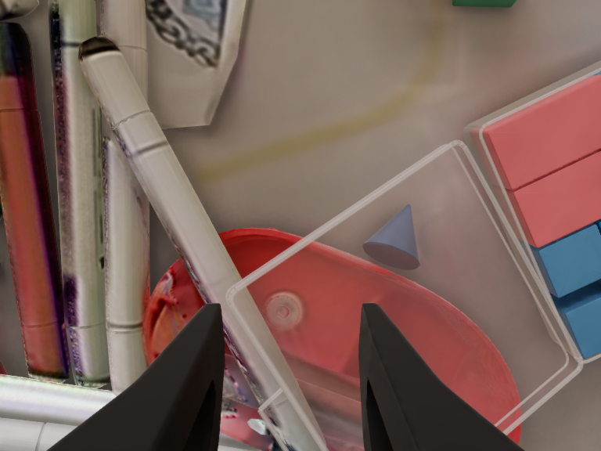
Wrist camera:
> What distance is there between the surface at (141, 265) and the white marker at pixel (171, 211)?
2.8 centimetres
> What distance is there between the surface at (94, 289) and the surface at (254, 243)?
5.5 centimetres
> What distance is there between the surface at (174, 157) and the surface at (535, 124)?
11.0 centimetres
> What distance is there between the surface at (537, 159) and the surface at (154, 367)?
14.0 centimetres
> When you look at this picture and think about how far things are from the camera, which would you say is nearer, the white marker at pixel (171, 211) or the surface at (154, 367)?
the surface at (154, 367)
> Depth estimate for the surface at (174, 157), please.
18.7 centimetres
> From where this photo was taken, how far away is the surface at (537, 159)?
18.7 centimetres
